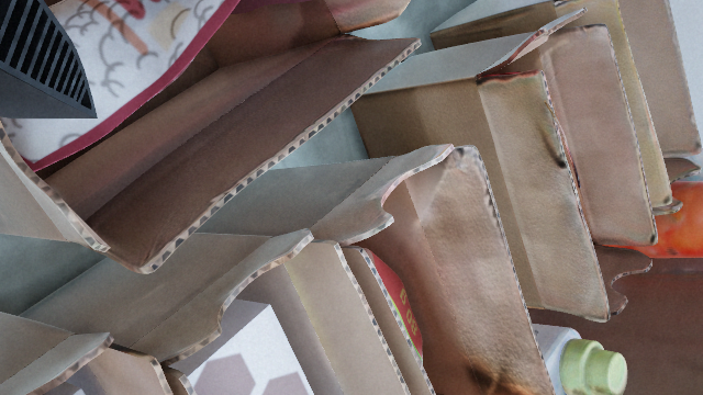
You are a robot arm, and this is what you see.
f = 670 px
**how far is the surface at (405,225) in front of gripper along the direction its pointing
A. 12 inches B. 54 inches C. 25 inches**
A

**how do i move the hand so it points straight at the surface at (525,139), left/right and up/down
A. 7 inches to the left, then 3 inches up B. 7 inches to the right, then 3 inches down C. 7 inches to the right, then 3 inches up D. 7 inches to the left, then 3 inches down**
C

**gripper has to go left to reach the surface at (405,225)?
A. No B. Yes**
A

**Say whether the surface at (297,158) is less than 30 inches from the pincer tips.
A. No B. Yes**
B

**Along the gripper's forward direction, how far do the fingertips have left to the surface at (525,139)?
A. 13 inches B. 10 inches**
A

